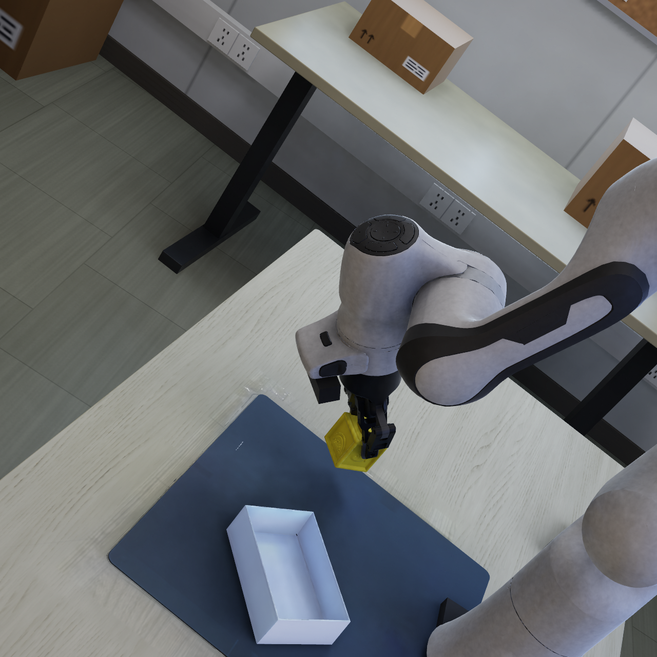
At what distance from the camera does the white box seen at <307, 592> appear, in centimeters? Just the number.
113.2

At what distance from the camera does point <153, 645> appear, in centimeters? Just the number.
97.5

At what distance from the camera does point <185, 396> appear, in centimeters? Just the number.
126.9

At what distance from the camera does point <112, 457> appear, in centimeters? Just the number.
112.6

At what distance from the camera does point <143, 408> appear, in centimeters? Just the number.
121.2

At what distance from the camera does point <54, 259> appear, in centimeters? Just the number.
254.5

